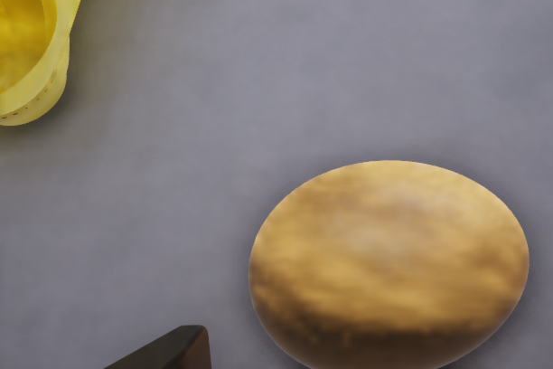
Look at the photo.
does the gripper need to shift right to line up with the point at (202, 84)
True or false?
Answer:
False
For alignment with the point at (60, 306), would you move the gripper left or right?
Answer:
left
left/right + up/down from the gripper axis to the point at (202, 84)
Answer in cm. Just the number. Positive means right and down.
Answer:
-5.4, -3.1
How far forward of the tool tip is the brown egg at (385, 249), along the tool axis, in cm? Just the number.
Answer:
1.3
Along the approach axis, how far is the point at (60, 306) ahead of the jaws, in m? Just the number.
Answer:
0.052
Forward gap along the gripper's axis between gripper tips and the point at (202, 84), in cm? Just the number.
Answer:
8.9
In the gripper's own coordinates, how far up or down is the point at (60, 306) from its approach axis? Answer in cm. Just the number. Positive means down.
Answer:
1.8
